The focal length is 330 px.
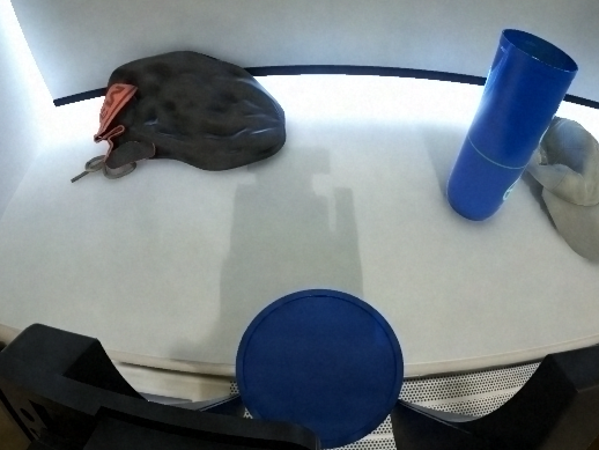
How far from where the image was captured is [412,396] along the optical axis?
39.7 cm

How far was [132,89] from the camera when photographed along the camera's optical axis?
41.1cm

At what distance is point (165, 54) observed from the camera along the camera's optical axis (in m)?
0.420

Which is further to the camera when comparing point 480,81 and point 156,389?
point 480,81

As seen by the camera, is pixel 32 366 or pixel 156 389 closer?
pixel 32 366

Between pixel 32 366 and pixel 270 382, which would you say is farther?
pixel 270 382

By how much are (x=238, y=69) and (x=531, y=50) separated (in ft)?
1.303

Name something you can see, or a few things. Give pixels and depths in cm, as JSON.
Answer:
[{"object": "blue tennis ball tube", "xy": [518, 98], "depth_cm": 22.0}, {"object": "light grey hat", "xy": [567, 196], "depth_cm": 33.1}]

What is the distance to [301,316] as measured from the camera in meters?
0.158

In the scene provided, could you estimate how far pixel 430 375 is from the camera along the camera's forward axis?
41.1cm

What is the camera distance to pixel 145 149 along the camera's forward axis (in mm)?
418

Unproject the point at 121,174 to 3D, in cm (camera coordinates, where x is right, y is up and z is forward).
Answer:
(-24.9, 7.1, 41.9)

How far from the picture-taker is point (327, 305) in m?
0.160

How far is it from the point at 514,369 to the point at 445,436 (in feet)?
1.489

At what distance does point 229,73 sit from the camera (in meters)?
0.462

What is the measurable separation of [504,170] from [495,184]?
0.069 ft

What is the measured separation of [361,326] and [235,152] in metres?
0.301

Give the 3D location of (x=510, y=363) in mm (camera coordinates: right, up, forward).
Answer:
(317, -212, 404)
